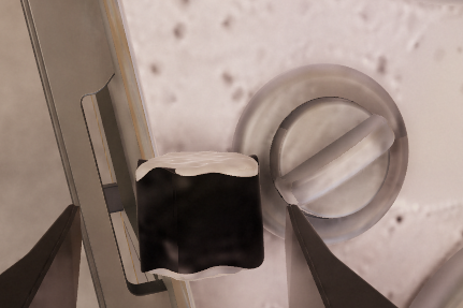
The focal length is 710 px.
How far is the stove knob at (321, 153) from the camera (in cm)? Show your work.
Real size: about 3.5 cm
Edges: (277, 131), (383, 183)
Size in the image = sqrt((383 - 277)^2 + (183 - 131)^2) = 118 px
Depth = focal length * real size / size in the image = 710 * 3.5 / 118 = 21.1 cm
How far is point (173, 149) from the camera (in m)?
0.204
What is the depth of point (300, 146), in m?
0.200
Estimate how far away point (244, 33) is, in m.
0.205
